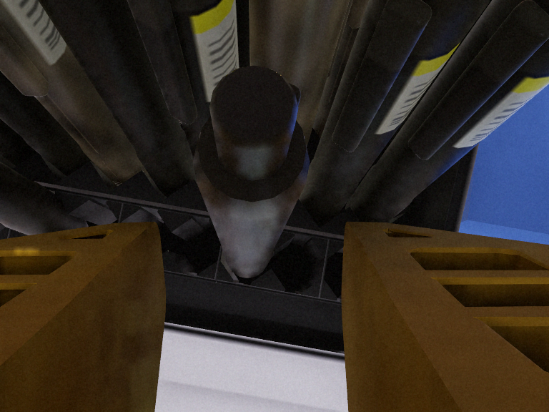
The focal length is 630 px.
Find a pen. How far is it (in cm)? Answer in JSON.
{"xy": [251, 141], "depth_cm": 4.1}
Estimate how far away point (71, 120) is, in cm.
11.1
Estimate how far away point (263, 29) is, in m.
0.067
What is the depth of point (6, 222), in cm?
12.7
